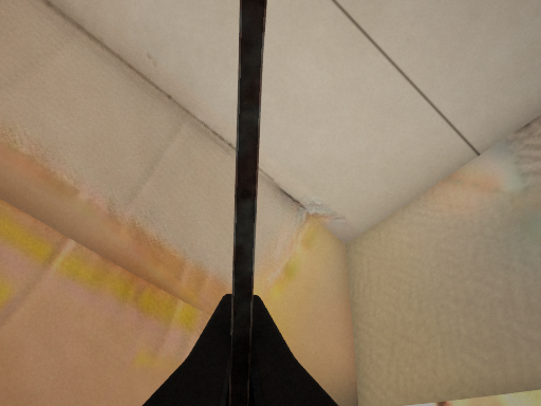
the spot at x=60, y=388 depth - 17 centimeters
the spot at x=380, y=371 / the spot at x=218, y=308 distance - 21 centimeters
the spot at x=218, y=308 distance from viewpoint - 9 centimeters
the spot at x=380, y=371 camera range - 26 centimeters
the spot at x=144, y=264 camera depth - 23 centimeters
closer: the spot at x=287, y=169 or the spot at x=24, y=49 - the spot at x=24, y=49
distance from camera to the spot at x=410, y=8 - 22 centimeters
